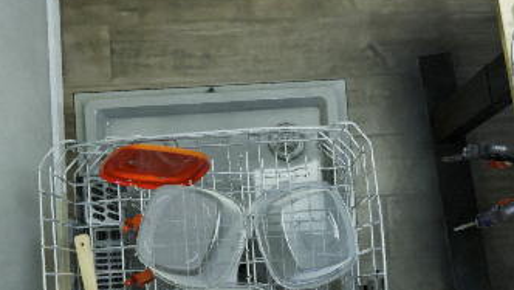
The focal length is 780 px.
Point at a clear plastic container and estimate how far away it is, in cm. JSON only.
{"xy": [180, 225], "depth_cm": 124.6}
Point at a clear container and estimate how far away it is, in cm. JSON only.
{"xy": [310, 222], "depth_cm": 128.5}
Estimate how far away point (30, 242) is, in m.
1.531
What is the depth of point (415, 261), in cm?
192.1
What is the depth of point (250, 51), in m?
1.919
